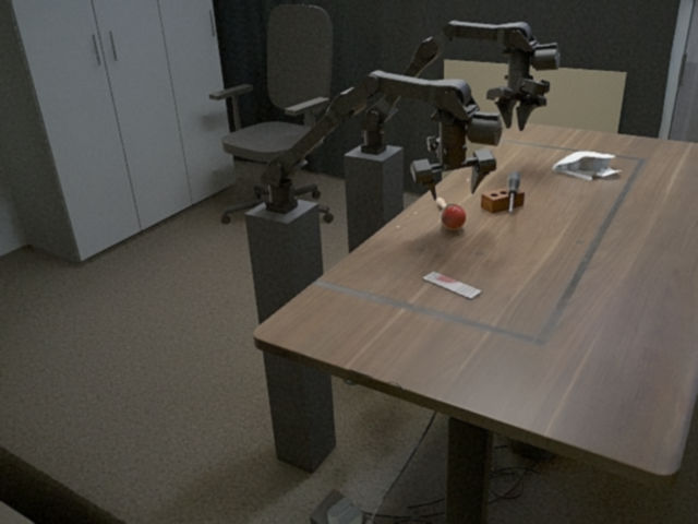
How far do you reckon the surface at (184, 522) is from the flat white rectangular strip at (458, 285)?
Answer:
about 1.17m
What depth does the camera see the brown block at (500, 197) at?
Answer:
about 1.66m
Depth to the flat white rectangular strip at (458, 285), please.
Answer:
about 1.36m
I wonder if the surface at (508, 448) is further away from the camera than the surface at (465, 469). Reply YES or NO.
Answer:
YES
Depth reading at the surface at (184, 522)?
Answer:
about 1.95m
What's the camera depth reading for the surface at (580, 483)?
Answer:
about 2.01m
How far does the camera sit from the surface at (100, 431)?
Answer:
about 2.31m
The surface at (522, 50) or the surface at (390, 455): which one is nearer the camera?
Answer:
the surface at (522, 50)
